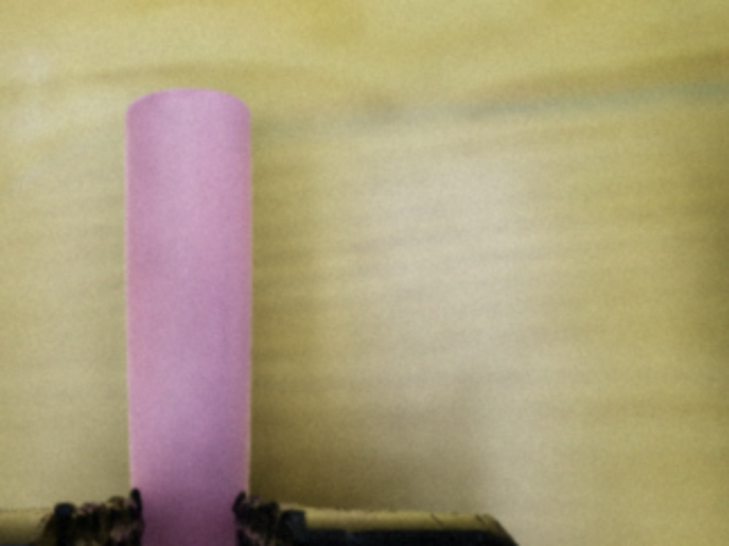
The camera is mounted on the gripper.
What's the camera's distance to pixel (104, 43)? Estimated at 17.3 centimetres.
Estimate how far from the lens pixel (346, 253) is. Maybe 17.1 centimetres.
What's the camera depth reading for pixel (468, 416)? Looks like 16.9 centimetres.
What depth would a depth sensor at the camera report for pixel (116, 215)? I'd estimate 17.0 centimetres.
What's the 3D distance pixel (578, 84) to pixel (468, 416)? It comes to 7.4 centimetres.
